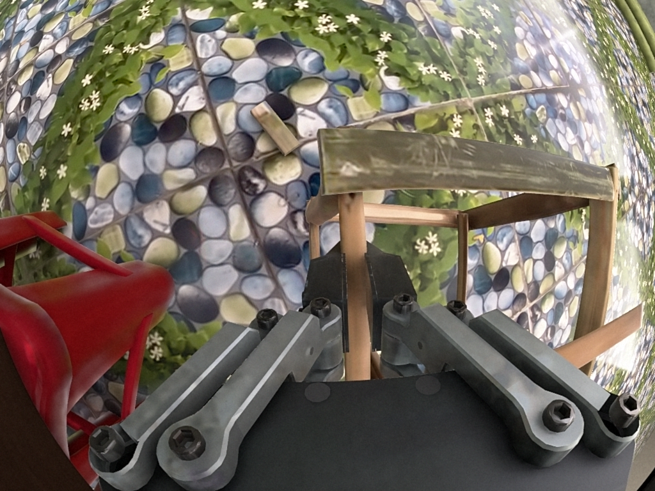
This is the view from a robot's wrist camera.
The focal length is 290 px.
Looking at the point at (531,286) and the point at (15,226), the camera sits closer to the point at (15,226).
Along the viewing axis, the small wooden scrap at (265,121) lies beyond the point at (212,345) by 297 mm.
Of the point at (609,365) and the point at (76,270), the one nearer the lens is the point at (76,270).
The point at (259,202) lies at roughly 364 mm from the camera.
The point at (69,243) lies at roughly 247 mm from the camera.
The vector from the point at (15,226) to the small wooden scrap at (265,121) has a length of 357 mm.
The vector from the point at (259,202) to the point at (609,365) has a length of 1174 mm.
